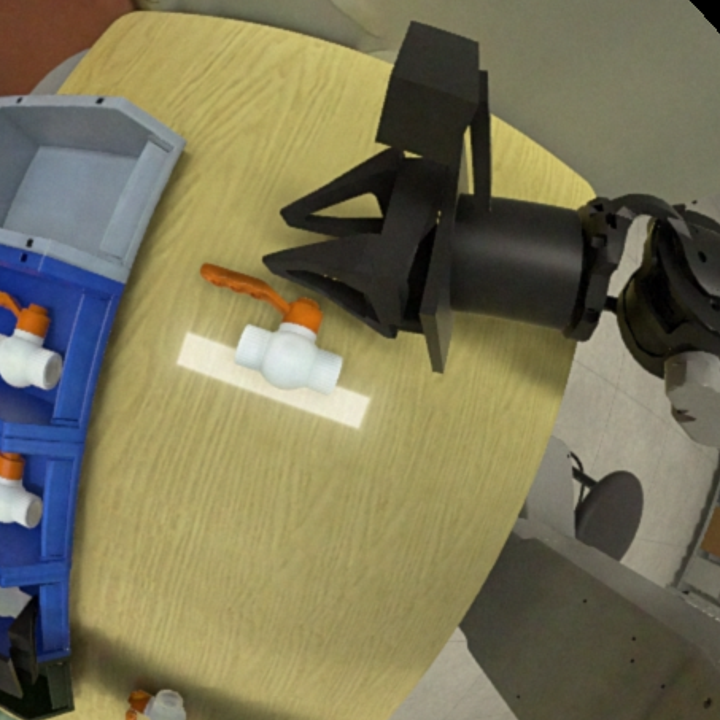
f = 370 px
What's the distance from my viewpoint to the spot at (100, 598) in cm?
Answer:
about 23 cm
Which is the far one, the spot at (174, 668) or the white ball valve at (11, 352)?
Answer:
the spot at (174, 668)
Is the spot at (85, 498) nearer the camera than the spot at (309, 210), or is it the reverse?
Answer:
the spot at (309, 210)
